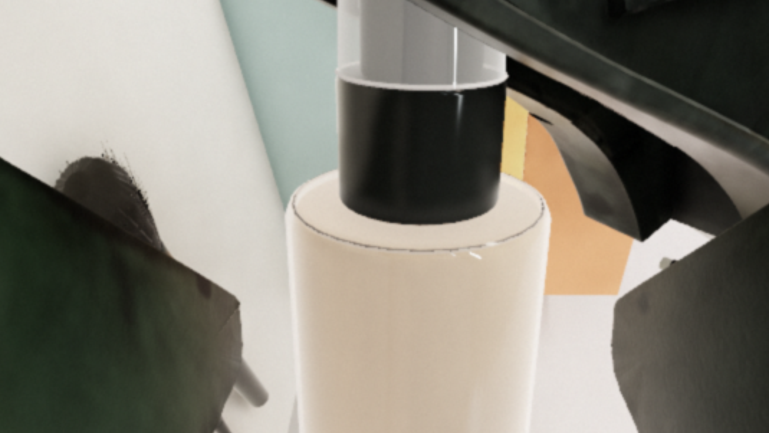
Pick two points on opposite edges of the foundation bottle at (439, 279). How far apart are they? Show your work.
Actual span ≈ 3.4 cm
Edge pixels: (288, 279), (544, 279)
Apparent span = 544 - 288 = 256 px
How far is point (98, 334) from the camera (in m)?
0.060
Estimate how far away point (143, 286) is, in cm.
6.9
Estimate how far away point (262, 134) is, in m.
0.337
